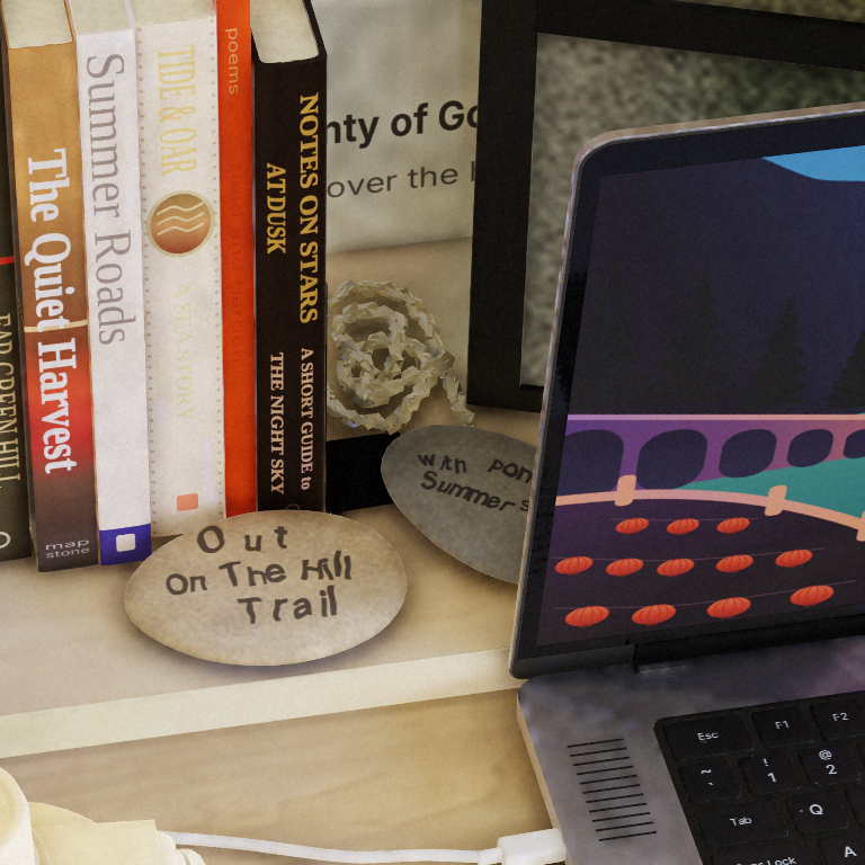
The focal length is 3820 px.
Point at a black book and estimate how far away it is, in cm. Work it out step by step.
Pixel: (290, 330)
Edges: (253, 256), (326, 255)
Size in the image = sqrt((326 - 253)^2 + (256 - 255)^2) = 73 px
True size: about 2.3 cm
Depth = focal length * true size / size in the image = 3820 * 2.3 / 73 = 120.4 cm
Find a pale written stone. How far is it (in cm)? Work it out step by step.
Pixel: (213, 591)
Edges: (126, 587), (406, 587)
Size in the image = 406 - 126 = 280 px
True size: about 8.9 cm
Depth = focal length * true size / size in the image = 3820 * 8.9 / 280 = 121.4 cm
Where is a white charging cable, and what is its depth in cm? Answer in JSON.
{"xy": [439, 854], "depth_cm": 115.2}
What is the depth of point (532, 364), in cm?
128.5
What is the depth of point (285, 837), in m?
1.17
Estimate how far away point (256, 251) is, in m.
1.17
